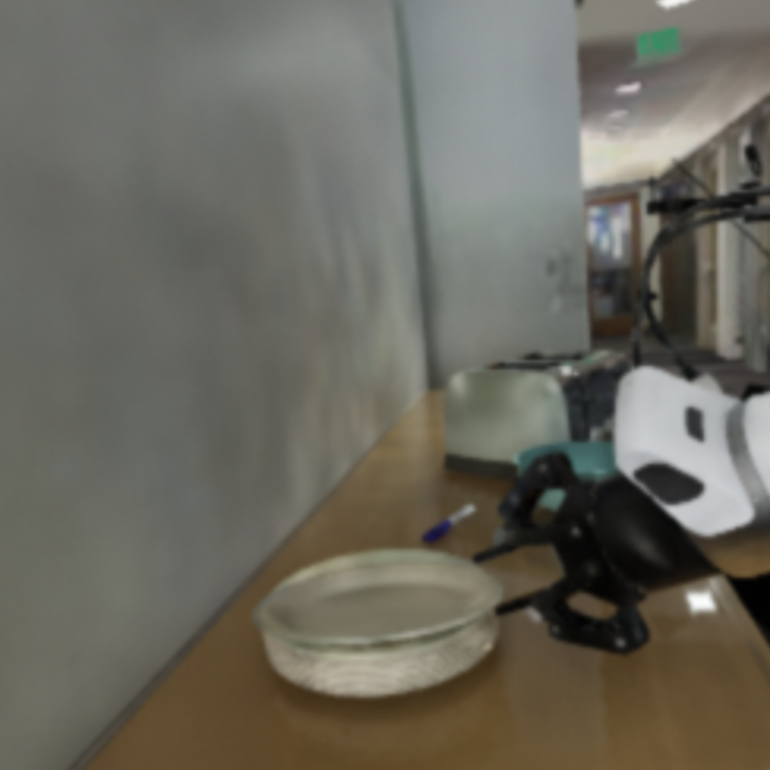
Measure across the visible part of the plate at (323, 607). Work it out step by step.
True size: about 21.7 cm
Edge pixels: (252, 616), (504, 591)
Size in the image = sqrt((504 - 252)^2 + (616 - 591)^2) = 253 px
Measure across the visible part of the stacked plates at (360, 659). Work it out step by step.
True size: about 19.0 cm
Edge pixels: (274, 668), (492, 647)
Size in the image = sqrt((492 - 274)^2 + (668 - 647)^2) = 219 px
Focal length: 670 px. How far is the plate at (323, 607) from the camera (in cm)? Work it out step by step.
Depth = focal length * true size / size in the image = 670 * 21.7 / 253 = 57.5 cm
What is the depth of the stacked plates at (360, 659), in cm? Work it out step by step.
Depth = focal length * true size / size in the image = 670 * 19.0 / 219 = 58.1 cm
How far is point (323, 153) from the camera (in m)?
1.379
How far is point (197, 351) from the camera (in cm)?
82.0
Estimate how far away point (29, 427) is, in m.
0.545
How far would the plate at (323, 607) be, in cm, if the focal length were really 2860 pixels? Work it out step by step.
Depth = focal length * true size / size in the image = 2860 * 21.7 / 253 = 245.3 cm
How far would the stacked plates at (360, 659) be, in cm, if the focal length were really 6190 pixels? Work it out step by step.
Depth = focal length * true size / size in the image = 6190 * 19.0 / 219 = 537.0 cm
